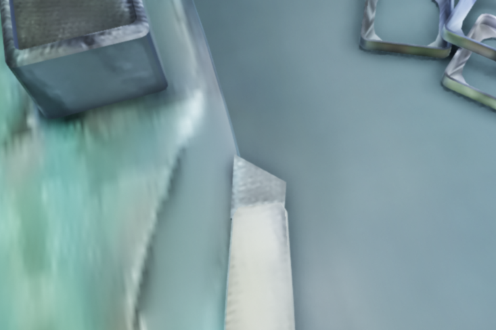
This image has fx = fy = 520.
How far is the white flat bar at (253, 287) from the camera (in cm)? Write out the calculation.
True span ≈ 2.2 cm
Opposite edges: (226, 287), (292, 287)
Span in the image = 292 - 226 = 66 px
Distance = focal length · true span / span in the image = 520 · 2.2 / 66 = 17.3 cm
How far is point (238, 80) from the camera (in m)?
0.231
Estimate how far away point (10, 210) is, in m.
0.200
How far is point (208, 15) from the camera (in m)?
0.249
